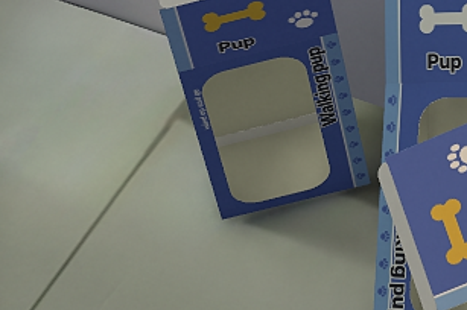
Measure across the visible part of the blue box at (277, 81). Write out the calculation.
Actual span ≈ 11.5 cm
Opposite edges: (187, 104), (345, 64)
Span in pixels = sqrt((345 - 187)^2 + (104 - 64)^2) = 163 px
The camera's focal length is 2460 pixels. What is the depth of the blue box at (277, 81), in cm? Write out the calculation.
Distance = focal length * actual span / span in pixels = 2460 * 11.5 / 163 = 173.6 cm
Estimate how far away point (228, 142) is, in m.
1.903
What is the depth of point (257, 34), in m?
1.715
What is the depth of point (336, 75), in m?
1.758
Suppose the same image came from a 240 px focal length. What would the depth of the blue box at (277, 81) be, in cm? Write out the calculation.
Distance = focal length * actual span / span in pixels = 240 * 11.5 / 163 = 16.9 cm
